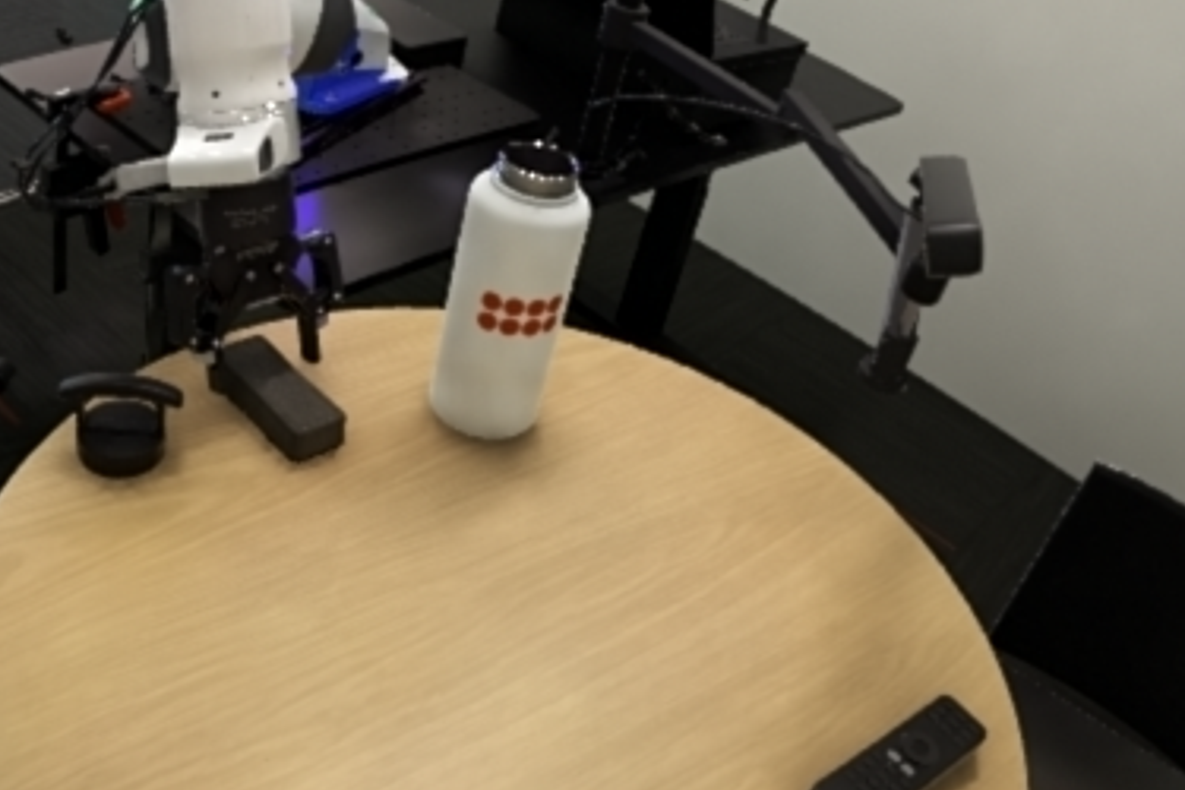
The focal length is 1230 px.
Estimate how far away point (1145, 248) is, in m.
2.141
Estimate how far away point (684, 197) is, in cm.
207.4
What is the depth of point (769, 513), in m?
0.999
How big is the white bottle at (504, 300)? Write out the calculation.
Physical size ≈ 23.7 cm
Opposite edges: (471, 435), (544, 145)
Size in pixels = √((544 − 471)² + (435 − 145)²) = 299 px
